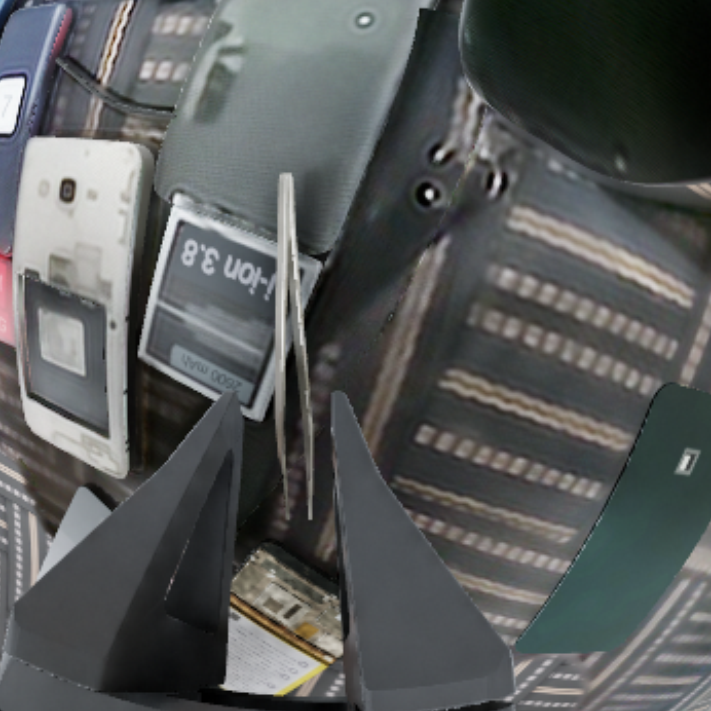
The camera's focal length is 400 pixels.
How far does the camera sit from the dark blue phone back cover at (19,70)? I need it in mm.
95 mm
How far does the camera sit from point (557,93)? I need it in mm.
63 mm
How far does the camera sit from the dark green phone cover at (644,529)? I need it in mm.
127 mm
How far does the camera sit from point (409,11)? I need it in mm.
87 mm
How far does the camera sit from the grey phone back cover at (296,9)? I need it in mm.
90 mm
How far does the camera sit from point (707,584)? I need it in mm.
135 mm
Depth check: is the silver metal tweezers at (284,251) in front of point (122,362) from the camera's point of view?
yes
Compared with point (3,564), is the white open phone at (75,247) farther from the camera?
no
